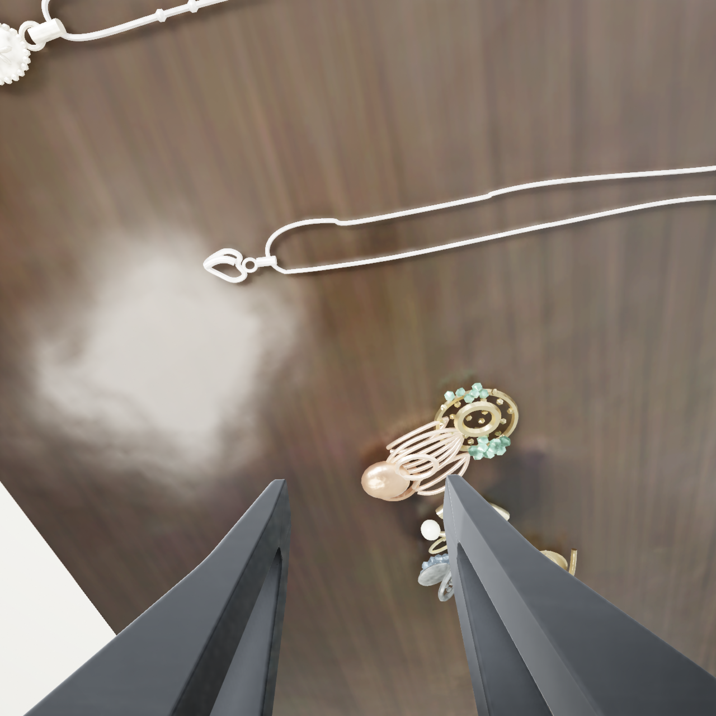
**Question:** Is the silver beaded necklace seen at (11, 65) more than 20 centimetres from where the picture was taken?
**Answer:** No

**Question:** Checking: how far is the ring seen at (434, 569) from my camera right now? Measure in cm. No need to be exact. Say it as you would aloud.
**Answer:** Eighteen centimetres

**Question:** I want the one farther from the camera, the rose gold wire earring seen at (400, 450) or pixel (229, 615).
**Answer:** The rose gold wire earring seen at (400, 450)

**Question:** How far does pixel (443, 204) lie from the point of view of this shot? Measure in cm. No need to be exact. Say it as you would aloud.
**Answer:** Thirteen centimetres

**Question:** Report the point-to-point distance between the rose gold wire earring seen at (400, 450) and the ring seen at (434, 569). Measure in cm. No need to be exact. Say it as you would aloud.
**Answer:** Six centimetres

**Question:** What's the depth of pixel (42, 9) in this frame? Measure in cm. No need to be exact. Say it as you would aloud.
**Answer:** Ten centimetres

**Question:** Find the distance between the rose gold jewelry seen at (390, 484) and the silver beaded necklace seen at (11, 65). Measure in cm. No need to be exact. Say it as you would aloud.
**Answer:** Sixteen centimetres

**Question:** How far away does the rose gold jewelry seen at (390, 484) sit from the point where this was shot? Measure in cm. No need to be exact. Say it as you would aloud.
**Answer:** Sixteen centimetres

